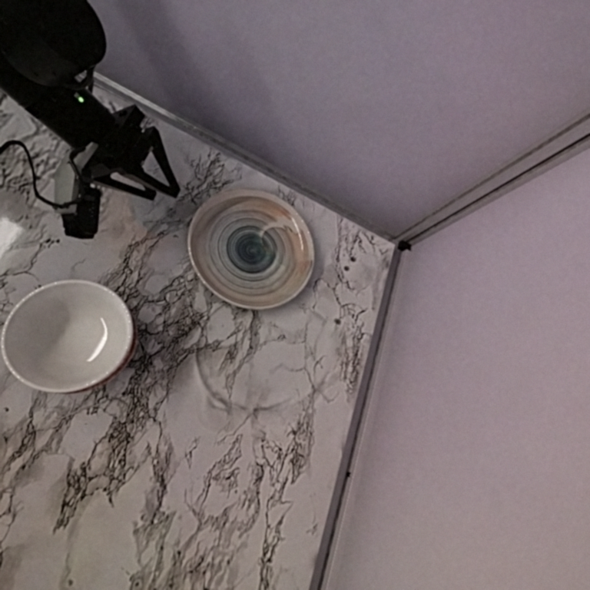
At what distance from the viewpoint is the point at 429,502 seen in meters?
0.39

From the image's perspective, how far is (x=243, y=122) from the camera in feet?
1.83

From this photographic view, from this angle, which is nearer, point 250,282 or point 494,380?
point 494,380

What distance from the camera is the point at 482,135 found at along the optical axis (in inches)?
17.62

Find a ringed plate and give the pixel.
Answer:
[273,262]

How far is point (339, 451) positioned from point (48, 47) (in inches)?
21.56

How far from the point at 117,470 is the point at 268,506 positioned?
198 mm

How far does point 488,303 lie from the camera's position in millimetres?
431

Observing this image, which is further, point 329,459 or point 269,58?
point 329,459

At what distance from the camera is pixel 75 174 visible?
1.090 ft

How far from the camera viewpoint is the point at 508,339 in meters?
0.38

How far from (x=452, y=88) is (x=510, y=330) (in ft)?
0.97

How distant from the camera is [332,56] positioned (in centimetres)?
41.7

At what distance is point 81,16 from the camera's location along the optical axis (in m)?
0.26

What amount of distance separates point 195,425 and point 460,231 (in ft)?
1.62

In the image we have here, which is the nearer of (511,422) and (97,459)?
(511,422)

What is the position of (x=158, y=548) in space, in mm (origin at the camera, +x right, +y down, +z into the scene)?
(-162, 301, 399)

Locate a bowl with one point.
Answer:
[71, 340]

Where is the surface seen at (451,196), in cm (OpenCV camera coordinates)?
(26.0, -16.4, 56.0)
